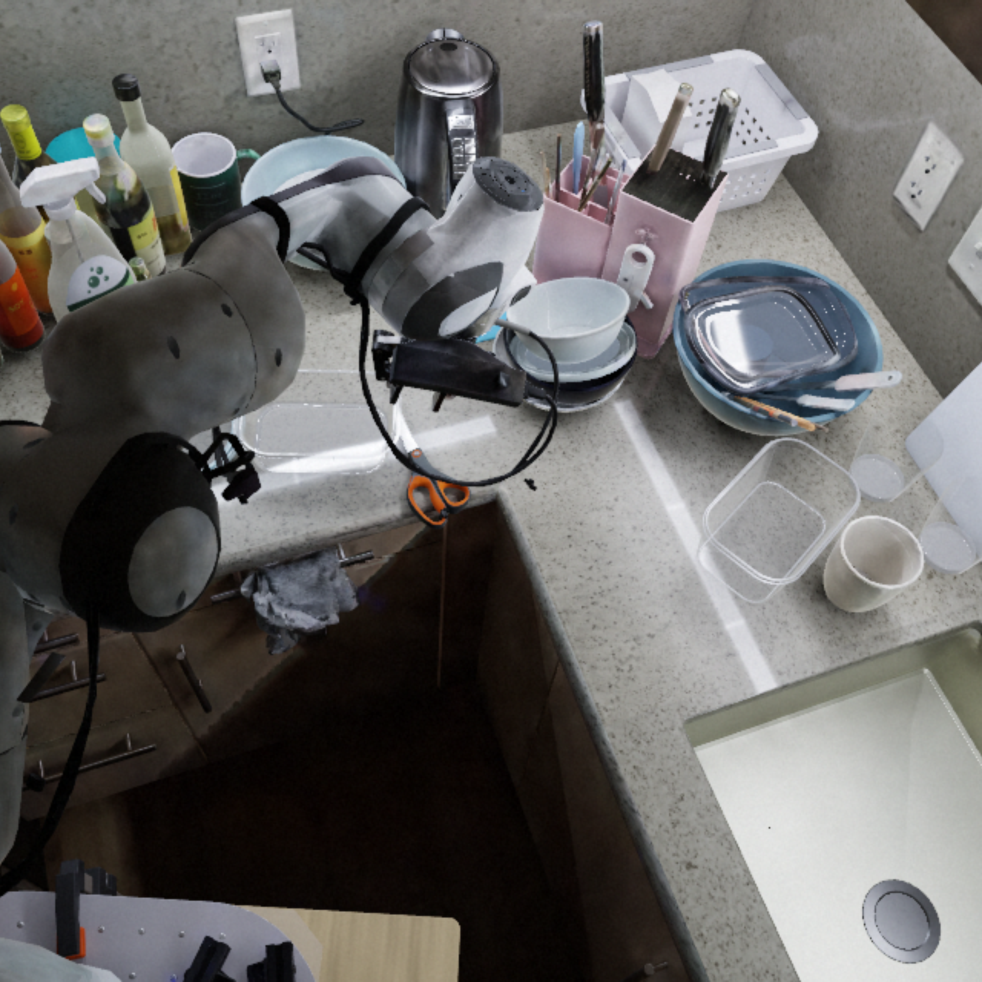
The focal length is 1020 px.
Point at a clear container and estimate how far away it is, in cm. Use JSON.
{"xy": [792, 502], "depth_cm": 126.5}
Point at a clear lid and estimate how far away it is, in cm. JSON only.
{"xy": [771, 352], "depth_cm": 125.2}
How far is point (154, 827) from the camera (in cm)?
184.6
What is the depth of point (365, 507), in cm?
122.8
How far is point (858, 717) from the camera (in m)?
1.284
